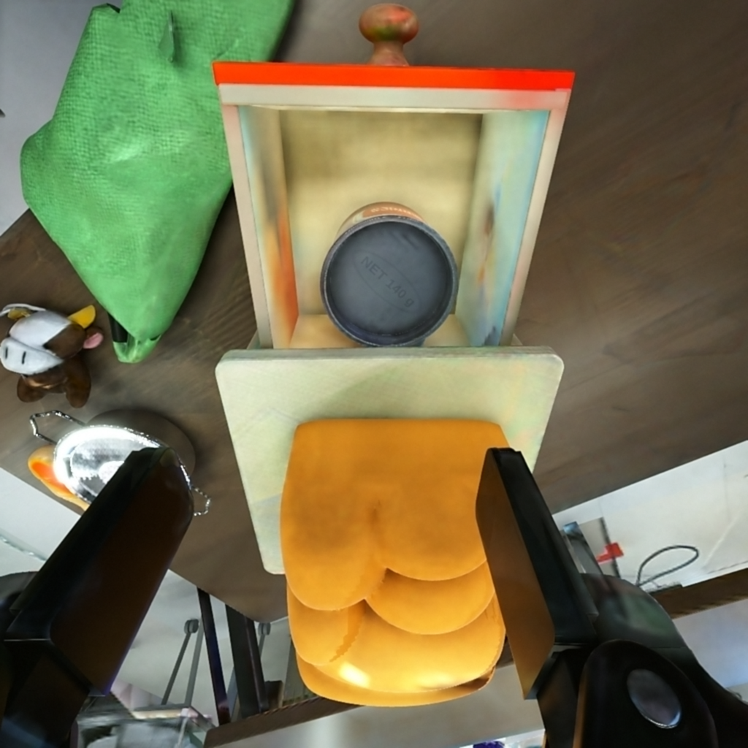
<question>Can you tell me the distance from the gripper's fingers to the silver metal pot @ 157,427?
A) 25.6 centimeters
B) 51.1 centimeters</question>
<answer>A) 25.6 centimeters</answer>
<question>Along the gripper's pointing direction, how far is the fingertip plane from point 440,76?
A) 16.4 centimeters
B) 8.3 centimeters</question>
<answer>B) 8.3 centimeters</answer>
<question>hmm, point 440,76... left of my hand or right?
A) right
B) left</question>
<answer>A) right</answer>
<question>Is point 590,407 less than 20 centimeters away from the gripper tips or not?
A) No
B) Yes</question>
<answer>A) No</answer>
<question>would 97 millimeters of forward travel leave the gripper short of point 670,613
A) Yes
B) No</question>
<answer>B) No</answer>
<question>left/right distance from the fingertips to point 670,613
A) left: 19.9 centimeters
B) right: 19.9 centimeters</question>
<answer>B) right: 19.9 centimeters</answer>
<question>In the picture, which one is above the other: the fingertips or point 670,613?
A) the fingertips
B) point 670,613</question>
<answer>A) the fingertips</answer>
